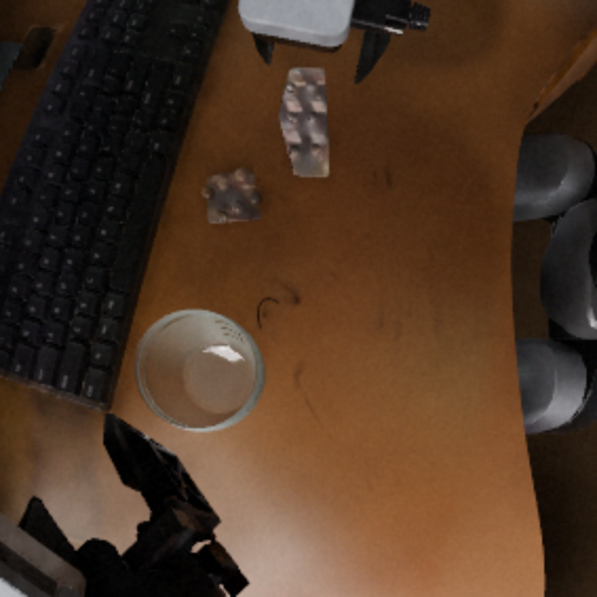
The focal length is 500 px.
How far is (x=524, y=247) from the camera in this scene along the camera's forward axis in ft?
3.76

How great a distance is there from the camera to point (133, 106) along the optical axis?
1.183ft

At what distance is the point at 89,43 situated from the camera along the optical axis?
1.196 feet

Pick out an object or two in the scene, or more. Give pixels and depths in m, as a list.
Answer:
- pill blister pack [304, 159]: 0.381 m
- black keyboard [89, 260]: 0.346 m
- clear container [205, 370]: 0.358 m

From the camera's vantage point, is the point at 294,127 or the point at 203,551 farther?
the point at 294,127

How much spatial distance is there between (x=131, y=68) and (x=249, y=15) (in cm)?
23.4

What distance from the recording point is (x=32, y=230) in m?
0.34

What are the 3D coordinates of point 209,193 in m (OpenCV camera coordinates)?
(-0.068, -0.080, 0.371)

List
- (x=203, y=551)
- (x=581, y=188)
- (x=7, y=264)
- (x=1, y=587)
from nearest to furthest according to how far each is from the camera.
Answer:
(x=1, y=587)
(x=203, y=551)
(x=7, y=264)
(x=581, y=188)

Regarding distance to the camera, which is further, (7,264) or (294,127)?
(294,127)

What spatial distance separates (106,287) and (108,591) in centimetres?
26.0

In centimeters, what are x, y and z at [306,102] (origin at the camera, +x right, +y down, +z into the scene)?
(0.8, -16.1, 38.8)

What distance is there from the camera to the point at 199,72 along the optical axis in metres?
0.38

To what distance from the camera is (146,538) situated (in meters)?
0.14

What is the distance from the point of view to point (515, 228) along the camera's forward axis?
1152 millimetres

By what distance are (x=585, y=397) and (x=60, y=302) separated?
1.496 ft

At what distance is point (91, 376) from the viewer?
33.2 cm

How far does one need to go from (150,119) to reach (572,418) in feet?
1.51
